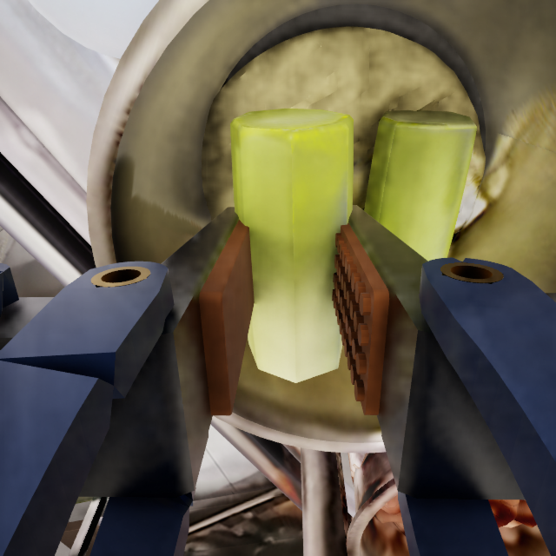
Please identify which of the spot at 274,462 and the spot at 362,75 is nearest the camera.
spot at 362,75

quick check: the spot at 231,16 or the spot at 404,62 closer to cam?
spot at 231,16

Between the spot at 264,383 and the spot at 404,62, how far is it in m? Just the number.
0.111

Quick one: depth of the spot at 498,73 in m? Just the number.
0.115

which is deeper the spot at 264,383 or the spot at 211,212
spot at 211,212

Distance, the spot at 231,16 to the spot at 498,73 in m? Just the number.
0.085

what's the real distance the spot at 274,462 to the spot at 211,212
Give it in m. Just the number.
0.194

